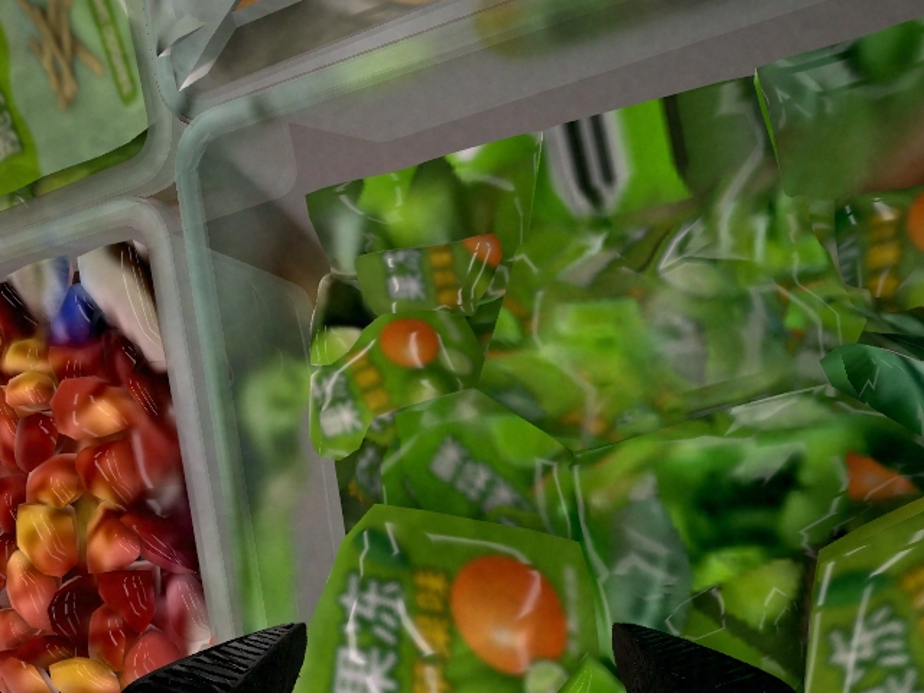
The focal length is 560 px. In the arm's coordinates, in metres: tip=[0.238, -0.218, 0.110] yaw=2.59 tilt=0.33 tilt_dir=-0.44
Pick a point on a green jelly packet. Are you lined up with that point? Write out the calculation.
Green jelly packet: pixel (467, 227)
Going straight down, the gripper lands at: (472, 588)
Gap right in the image ≈ -0.011 m
Gap up in the image ≈ 0.136 m
Image right, in the arm's axes = (cos(yaw), sin(yaw)) = (cos(2.59), sin(2.59)) = (-0.852, 0.524)
Image up, in the arm's axes = (-sin(yaw), cos(yaw)) = (-0.524, -0.852)
Move = gap right * image right + gap up * image up = -0.011 * (-0.852, 0.524) + 0.136 * (-0.524, -0.852) = (-0.062, -0.122) m
Goal = tip + move = (0.238, -0.218) + (-0.062, -0.122) = (0.176, -0.340) m
Length of the move = sqrt((-0.062)^2 + (-0.122)^2) = 0.137 m
Lined up (within 0.02 m)? 0.137 >= 0.02, so no
